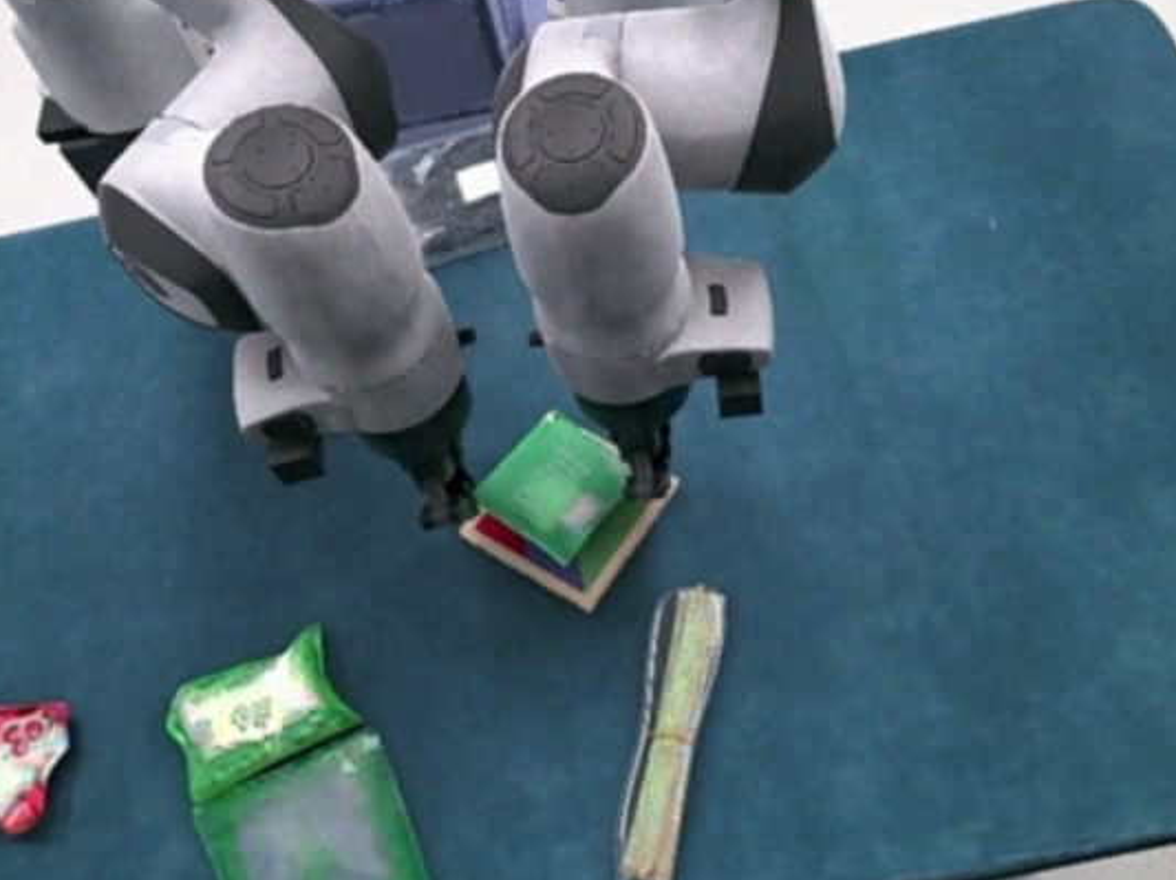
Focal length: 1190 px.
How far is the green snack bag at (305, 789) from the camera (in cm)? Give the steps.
Physical size ≈ 13.5 cm
Edges: (198, 829), (388, 760)
Apparent size = √((388 - 198)² + (829 - 760)²) = 202 px
Distance from the camera = focal length × physical size / apparent size = 1190 × 13.5 / 202 = 79.5 cm
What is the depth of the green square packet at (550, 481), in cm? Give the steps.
Physical size ≈ 8.1 cm
Edges: (514, 451), (597, 520)
Apparent size = √((597 - 514)² + (520 - 451)²) = 108 px
Distance from the camera = focal length × physical size / apparent size = 1190 × 8.1 / 108 = 89.2 cm
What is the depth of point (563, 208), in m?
0.548
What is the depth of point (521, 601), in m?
0.855
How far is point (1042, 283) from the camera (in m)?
0.918
